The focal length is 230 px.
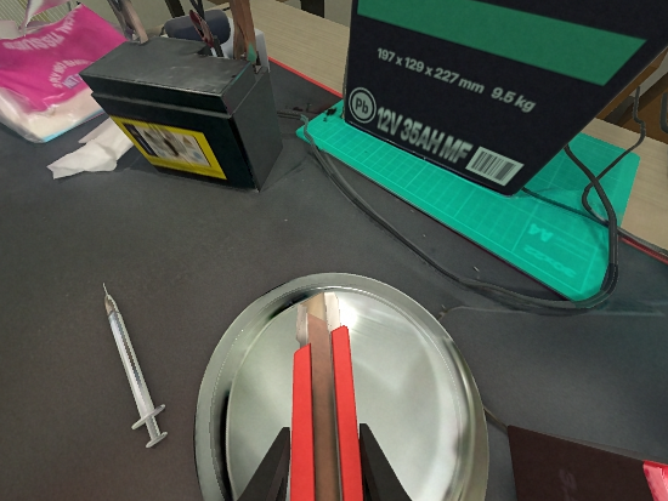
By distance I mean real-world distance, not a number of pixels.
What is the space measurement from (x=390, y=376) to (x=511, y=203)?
0.187 metres

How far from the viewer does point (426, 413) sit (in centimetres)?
13.7

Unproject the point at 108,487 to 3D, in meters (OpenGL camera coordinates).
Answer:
(-0.121, -0.127, -0.120)

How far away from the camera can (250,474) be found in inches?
4.81

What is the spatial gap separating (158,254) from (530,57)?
0.964 ft

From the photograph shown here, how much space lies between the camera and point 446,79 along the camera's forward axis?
0.580ft

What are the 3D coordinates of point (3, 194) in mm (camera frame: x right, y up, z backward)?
(-316, 53, -212)

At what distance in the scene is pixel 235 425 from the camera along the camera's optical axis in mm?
132

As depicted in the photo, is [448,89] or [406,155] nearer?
[448,89]

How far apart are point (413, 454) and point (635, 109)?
1.535 ft

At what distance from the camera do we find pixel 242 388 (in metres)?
0.141

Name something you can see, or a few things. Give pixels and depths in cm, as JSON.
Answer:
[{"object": "small black battery", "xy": [226, 124], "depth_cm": 15.5}, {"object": "green cutting mat", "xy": [541, 246], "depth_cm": 19.1}, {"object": "pink tissue pack", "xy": [43, 85], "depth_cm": 24.1}]

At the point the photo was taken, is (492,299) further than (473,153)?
No

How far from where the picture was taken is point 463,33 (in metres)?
0.154

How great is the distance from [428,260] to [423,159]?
0.375 feet

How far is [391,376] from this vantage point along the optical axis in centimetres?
14.6

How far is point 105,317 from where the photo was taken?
16.1 cm

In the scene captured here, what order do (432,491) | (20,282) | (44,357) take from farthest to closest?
(20,282), (44,357), (432,491)
